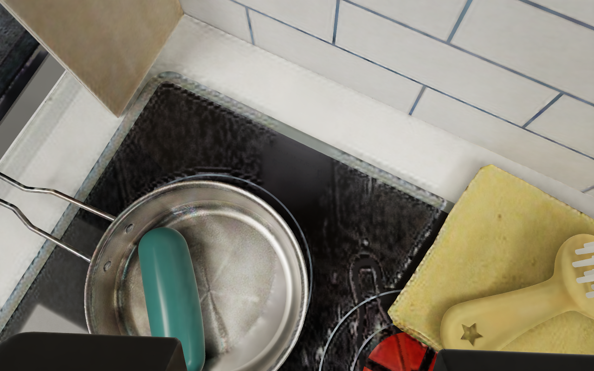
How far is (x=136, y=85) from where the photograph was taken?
0.268 meters

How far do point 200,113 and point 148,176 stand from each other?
4.4 centimetres

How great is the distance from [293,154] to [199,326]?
0.099 m

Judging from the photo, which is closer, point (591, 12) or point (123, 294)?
point (591, 12)

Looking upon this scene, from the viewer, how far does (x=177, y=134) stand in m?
0.258

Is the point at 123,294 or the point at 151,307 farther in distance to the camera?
the point at 123,294

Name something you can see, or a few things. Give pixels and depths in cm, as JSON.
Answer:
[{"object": "yellow brush", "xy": [541, 307], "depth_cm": 21.7}, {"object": "teal green cylinder", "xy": [160, 291], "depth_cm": 21.1}]

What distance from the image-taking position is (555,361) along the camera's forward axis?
1.90 inches

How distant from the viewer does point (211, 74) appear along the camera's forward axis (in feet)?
0.893

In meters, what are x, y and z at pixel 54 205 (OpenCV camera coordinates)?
(-0.129, 0.011, 0.253)

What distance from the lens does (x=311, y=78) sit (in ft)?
0.888

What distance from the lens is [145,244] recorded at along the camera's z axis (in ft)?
0.716

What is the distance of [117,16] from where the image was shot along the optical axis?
225mm

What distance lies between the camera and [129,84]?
0.261 m

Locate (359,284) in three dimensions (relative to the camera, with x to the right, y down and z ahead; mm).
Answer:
(31, 49, 237)

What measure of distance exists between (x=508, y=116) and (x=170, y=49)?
0.186 m

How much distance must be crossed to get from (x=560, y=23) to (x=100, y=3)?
0.184 m

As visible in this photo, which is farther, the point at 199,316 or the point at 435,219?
the point at 435,219
